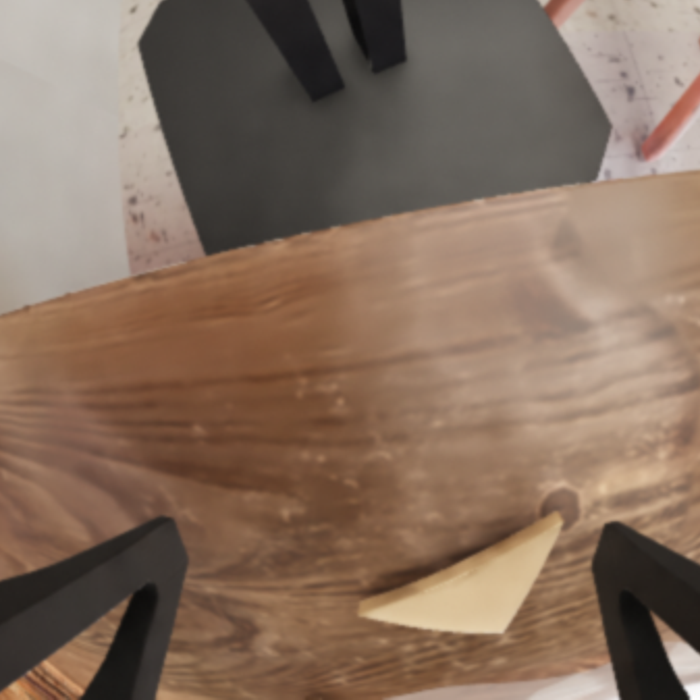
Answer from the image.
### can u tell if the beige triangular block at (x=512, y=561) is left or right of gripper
My answer: right.

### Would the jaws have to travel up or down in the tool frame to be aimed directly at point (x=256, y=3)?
You'd move up.

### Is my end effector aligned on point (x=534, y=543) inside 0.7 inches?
no

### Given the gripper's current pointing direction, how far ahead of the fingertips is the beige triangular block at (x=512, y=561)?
2 centimeters in the pointing direction.

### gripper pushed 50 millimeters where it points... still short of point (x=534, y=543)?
no

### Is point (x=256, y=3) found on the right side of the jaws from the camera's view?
no

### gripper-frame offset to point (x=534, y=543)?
The gripper should go 4 centimeters to the right, 2 centimeters down and 2 centimeters forward.

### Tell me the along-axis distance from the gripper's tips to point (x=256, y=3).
Still 33 centimeters.

